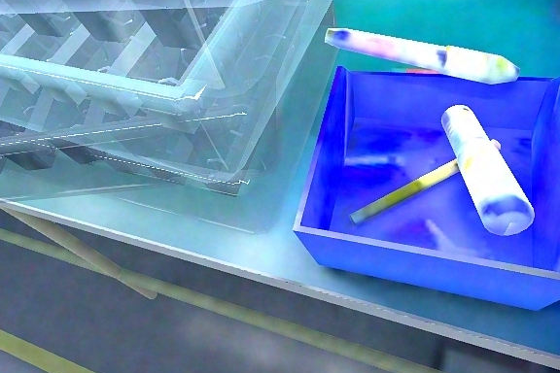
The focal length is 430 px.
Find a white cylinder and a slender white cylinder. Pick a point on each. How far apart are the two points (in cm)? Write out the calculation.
White cylinder: at (461, 128), depth ≈ 24.8 cm
Slender white cylinder: at (379, 48), depth ≈ 26.7 cm
Gap in the image plane ≈ 6.6 cm
Depth gap = 26.7 - 24.8 = 1.9 cm
Distance = √(gap in the image plane² + depth gap²) = √(6.6² + 1.9²) = 6.9 cm
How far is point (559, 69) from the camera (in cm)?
28.7
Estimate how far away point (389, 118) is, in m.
0.299
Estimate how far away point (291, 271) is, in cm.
26.2
